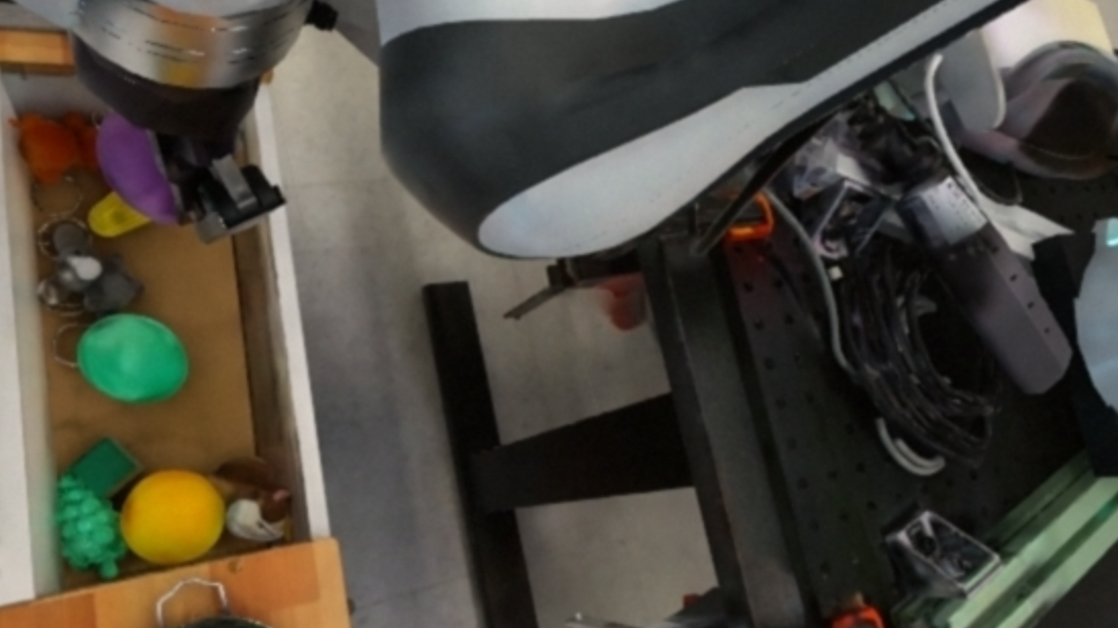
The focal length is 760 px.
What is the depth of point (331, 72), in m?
1.190
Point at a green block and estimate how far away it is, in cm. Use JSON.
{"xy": [105, 459], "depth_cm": 50.8}
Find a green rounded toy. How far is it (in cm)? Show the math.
Location: (139, 368)
Endpoints: (132, 314), (132, 401)
Span in pixels = 401 - 314 = 87 px
Actual span ≈ 5.8 cm
Depth = focal length × actual span / span in pixels = 760 × 5.8 / 87 = 50.7 cm
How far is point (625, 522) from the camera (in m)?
1.219
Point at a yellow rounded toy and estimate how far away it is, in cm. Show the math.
Location: (178, 531)
Endpoints: (138, 484), (205, 551)
Span in pixels = √((205 - 138)² + (551 - 484)²) = 95 px
Actual span ≈ 6.1 cm
Depth = focal length × actual span / span in pixels = 760 × 6.1 / 95 = 48.8 cm
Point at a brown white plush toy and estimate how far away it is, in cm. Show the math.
Location: (237, 478)
Endpoints: (233, 456), (273, 539)
Span in pixels = √((273 - 233)² + (539 - 456)²) = 92 px
Actual span ≈ 6.3 cm
Depth = focal length × actual span / span in pixels = 760 × 6.3 / 92 = 52.0 cm
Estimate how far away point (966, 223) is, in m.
0.466
